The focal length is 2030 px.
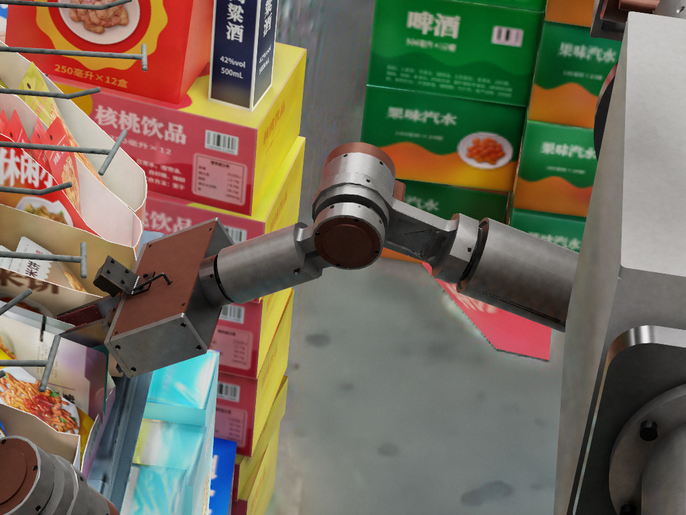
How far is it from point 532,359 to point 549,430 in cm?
17.5

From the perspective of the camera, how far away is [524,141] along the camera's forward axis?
3.298m

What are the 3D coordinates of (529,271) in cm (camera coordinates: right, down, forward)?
(16.4, 1.3, 178.8)

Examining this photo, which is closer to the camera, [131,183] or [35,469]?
[35,469]

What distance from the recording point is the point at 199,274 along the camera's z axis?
1804 millimetres

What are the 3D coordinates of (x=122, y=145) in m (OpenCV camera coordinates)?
(-0.272, -0.138, 2.504)

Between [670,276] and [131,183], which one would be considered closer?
[670,276]

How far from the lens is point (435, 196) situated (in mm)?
3441

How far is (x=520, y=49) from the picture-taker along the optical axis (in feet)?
10.677

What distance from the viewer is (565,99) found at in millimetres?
3250

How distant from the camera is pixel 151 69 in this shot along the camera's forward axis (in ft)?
8.012

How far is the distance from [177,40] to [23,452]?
1.121 metres

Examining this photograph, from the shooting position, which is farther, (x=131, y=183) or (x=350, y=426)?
(x=350, y=426)

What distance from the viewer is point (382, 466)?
310.8 cm

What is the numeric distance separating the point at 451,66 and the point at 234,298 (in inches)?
61.21

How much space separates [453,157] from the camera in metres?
3.395

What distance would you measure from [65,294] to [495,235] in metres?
0.409
